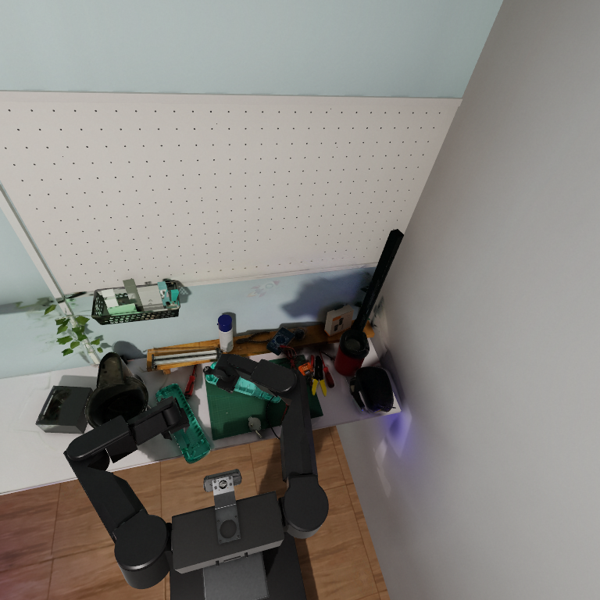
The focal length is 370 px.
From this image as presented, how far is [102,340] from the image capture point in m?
1.48

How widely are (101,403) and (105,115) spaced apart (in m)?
0.98

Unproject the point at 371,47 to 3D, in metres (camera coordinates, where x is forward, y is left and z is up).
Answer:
(0.893, -0.171, 0.604)

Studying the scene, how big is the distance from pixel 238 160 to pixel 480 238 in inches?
27.82

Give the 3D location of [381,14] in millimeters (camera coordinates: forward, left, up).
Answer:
(846, -185, 646)

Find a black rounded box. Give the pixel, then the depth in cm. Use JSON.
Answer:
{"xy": [379, 379], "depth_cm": 161.5}

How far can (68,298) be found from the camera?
49.95 inches

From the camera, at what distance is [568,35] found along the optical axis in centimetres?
74.9

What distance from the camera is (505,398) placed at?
1.02 m

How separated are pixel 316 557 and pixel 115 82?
7.652 feet

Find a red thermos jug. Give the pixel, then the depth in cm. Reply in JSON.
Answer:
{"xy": [358, 351], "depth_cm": 156.2}

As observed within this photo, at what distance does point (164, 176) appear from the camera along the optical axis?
1010 mm

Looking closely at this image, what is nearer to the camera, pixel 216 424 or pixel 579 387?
pixel 579 387

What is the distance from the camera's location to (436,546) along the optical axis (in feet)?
4.83

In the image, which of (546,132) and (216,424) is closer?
(546,132)

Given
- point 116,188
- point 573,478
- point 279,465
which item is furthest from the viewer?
point 279,465

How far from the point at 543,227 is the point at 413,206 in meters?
0.52

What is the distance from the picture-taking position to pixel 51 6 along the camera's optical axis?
2.302 feet

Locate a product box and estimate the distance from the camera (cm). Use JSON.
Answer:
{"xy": [342, 322], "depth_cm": 170.7}

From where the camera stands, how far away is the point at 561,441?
873 millimetres

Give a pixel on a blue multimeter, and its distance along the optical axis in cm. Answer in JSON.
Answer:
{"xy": [276, 344], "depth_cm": 164.7}

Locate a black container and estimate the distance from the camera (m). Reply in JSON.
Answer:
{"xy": [106, 375], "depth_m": 1.359}
